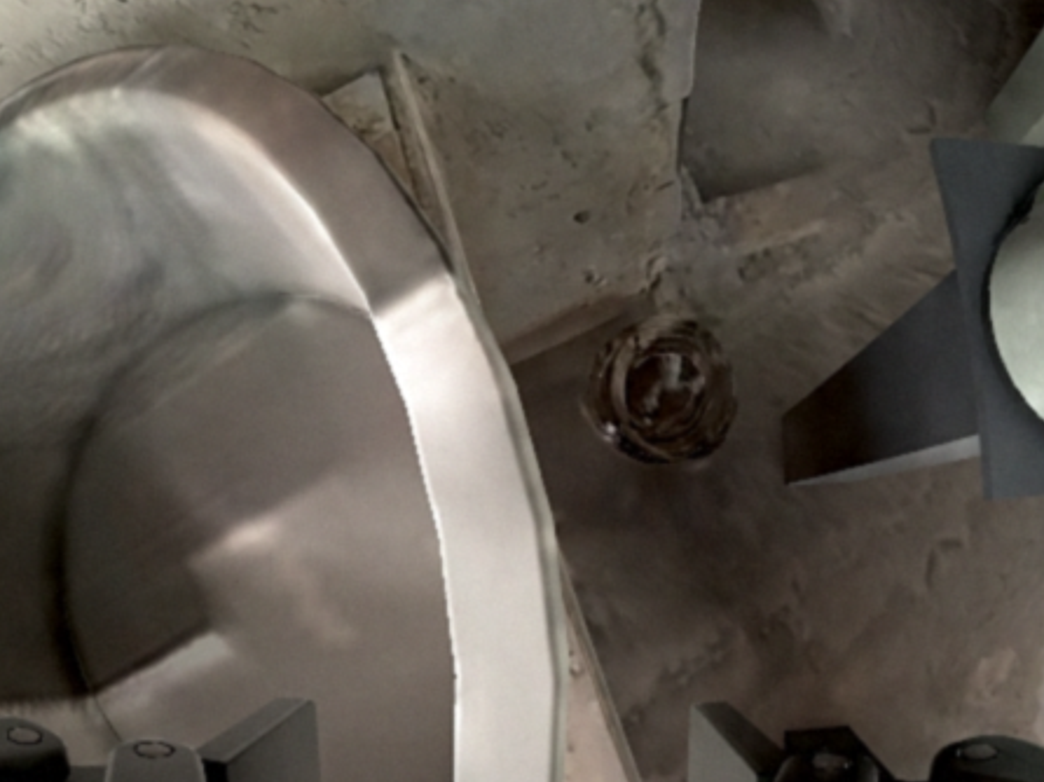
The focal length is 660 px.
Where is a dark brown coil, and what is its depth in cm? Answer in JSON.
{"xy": [654, 361], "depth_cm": 113.9}
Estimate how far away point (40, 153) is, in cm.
23.7
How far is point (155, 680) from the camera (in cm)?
38.6
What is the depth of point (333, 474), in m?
0.381
